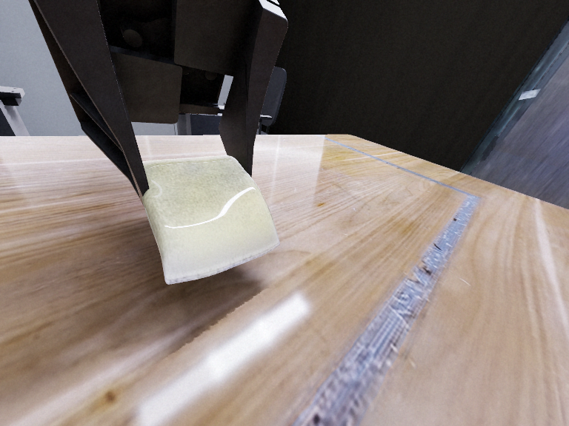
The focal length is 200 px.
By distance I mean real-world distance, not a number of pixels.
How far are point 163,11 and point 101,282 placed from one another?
173 millimetres

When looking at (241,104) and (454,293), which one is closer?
(241,104)

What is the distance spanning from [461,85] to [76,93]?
2.02m

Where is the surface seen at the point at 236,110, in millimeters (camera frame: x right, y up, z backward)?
(-37, 79, -152)

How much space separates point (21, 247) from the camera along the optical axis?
13.9 centimetres

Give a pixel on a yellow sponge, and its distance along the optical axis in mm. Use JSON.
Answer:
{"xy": [198, 193], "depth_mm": 127}

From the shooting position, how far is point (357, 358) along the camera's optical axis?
11.8 centimetres

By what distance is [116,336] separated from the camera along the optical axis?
106mm

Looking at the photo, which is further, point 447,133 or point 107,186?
point 447,133

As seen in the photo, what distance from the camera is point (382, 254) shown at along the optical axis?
204 mm

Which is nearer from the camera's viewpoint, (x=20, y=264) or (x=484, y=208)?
(x=20, y=264)

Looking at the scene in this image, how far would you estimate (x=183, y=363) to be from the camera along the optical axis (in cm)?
10.1

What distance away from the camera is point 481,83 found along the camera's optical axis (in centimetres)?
129.9

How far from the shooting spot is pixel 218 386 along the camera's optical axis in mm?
96

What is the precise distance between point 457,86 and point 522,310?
1860 millimetres

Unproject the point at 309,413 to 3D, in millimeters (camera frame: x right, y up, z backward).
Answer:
(12, -96, -94)

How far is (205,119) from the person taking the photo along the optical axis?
0.65m

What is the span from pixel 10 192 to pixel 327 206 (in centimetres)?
32.3
